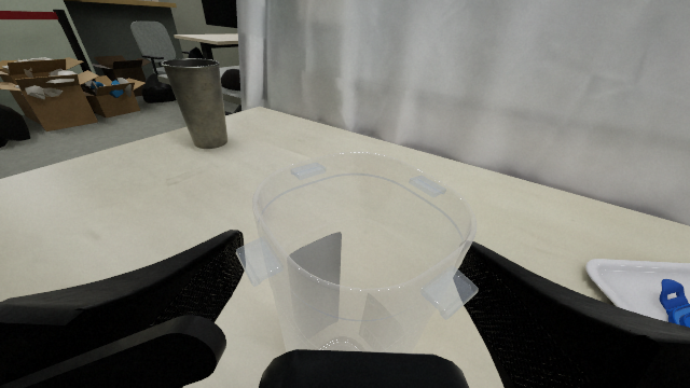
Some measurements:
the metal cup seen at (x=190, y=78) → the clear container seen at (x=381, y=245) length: 43 cm
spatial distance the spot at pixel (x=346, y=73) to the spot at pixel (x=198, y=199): 40 cm
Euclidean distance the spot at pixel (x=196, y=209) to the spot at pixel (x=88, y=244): 11 cm
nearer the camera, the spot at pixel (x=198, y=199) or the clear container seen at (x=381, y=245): The clear container seen at (x=381, y=245)
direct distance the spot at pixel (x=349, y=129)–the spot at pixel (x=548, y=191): 41 cm
